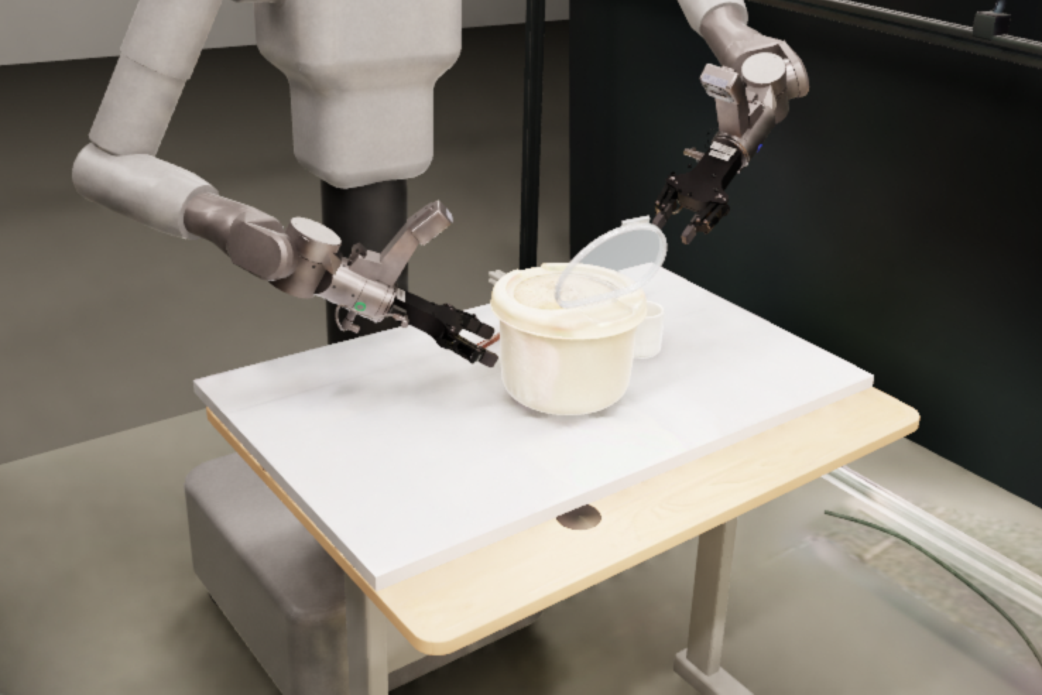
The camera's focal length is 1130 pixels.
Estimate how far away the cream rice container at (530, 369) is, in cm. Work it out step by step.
Real size ~ 16.9 cm
Edge pixels: (501, 366), (630, 372)
Size in the image = sqrt((630 - 501)**2 + (372 - 366)**2) = 129 px
Distance = focal length * real size / size in the image = 1130 * 16.9 / 129 = 148.0 cm
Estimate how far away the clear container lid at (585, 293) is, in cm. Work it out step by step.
Real size ~ 21.2 cm
Edge pixels: (511, 327), (664, 257)
Size in the image = sqrt((664 - 511)**2 + (327 - 257)**2) = 168 px
Distance = focal length * real size / size in the image = 1130 * 21.2 / 168 = 142.6 cm
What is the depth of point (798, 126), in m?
2.803
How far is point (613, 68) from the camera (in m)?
3.309
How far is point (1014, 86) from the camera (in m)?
2.314
